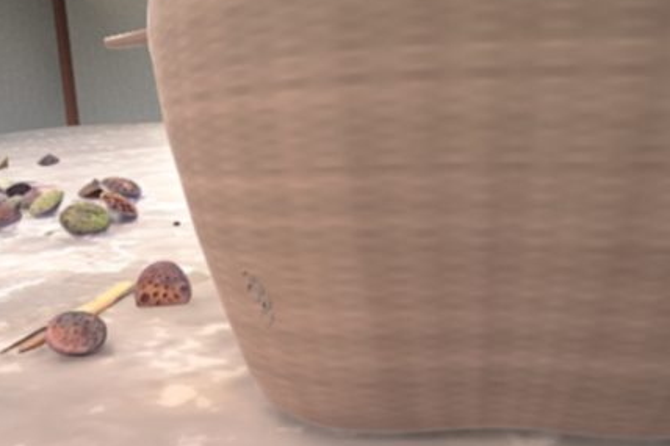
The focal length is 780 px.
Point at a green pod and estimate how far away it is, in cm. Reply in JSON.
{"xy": [75, 223], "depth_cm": 169.9}
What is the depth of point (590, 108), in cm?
50.1
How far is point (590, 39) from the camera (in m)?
0.48
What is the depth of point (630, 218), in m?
0.53
